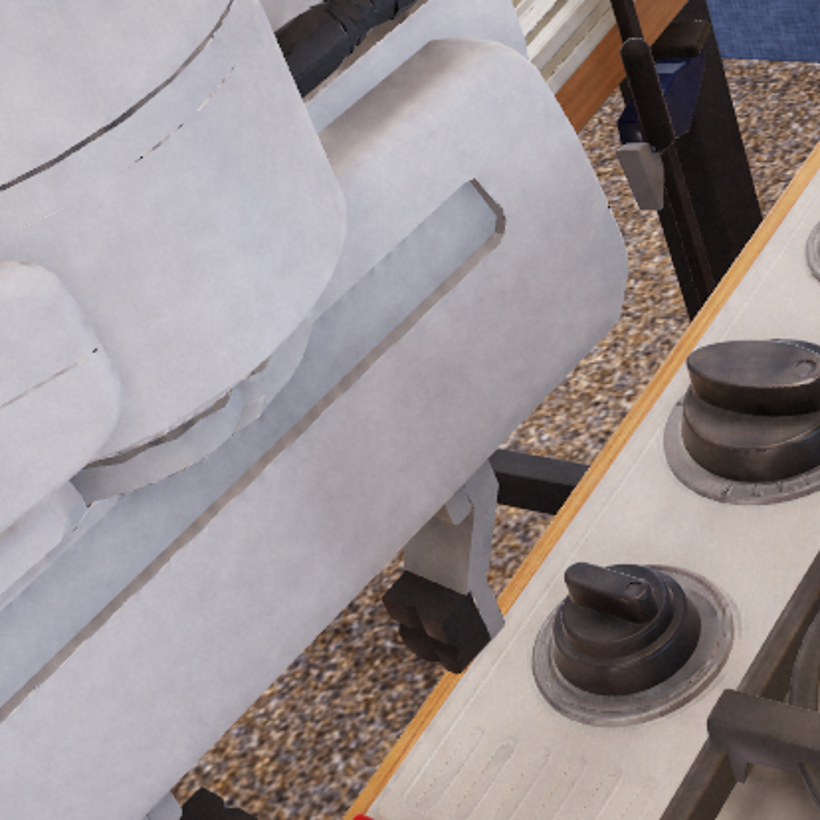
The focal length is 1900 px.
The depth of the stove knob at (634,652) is 17.1 inches.
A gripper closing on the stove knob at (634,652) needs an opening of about 1.4 inches.
